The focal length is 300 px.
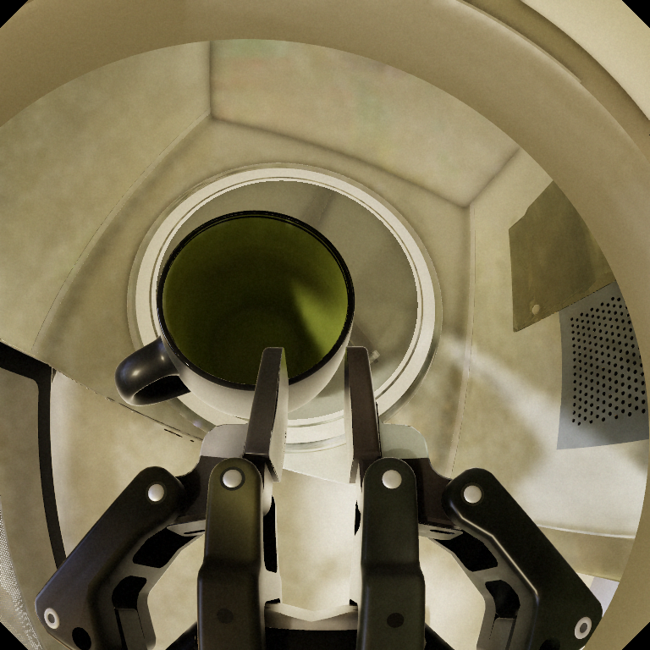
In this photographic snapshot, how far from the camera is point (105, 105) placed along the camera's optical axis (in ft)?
0.468

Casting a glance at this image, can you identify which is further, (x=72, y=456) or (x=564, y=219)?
(x=72, y=456)

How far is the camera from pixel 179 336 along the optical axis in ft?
0.582

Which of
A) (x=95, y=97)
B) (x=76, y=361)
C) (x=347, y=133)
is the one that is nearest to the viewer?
(x=95, y=97)

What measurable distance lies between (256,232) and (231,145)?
216 mm

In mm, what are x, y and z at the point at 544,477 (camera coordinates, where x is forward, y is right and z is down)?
(122, 121, 84)

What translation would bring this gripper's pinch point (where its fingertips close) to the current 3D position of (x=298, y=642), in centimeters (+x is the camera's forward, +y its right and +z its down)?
(-6.6, -0.2, 4.5)

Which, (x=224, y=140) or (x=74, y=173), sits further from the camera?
(x=224, y=140)

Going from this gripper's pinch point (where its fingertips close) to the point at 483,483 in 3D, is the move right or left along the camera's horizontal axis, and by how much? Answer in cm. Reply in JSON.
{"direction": "right", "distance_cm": 3.8}

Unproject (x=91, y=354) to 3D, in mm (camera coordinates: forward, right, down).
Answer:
(192, -186, 23)

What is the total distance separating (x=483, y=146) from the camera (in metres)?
0.255

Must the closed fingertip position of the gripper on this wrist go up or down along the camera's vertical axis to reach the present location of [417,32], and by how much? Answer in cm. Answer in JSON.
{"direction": "up", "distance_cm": 4.0}

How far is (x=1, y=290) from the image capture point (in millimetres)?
117

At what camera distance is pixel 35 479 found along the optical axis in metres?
0.144

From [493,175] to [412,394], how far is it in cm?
26.3

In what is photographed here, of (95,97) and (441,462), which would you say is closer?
(95,97)

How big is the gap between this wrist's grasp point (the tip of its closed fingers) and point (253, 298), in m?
0.140

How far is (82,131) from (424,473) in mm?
274

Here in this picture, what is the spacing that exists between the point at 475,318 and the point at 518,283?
60 mm

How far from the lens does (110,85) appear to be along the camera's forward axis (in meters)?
0.134

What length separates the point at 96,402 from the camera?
8.82 inches

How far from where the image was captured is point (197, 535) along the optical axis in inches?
2.54

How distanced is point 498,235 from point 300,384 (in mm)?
247

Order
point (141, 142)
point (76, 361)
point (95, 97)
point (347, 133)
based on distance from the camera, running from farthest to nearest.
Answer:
point (347, 133) → point (141, 142) → point (76, 361) → point (95, 97)

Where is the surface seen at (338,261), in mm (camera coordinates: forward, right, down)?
(139, 6, -30)

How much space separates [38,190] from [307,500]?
1.067 feet

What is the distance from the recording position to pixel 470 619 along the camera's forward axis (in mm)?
212
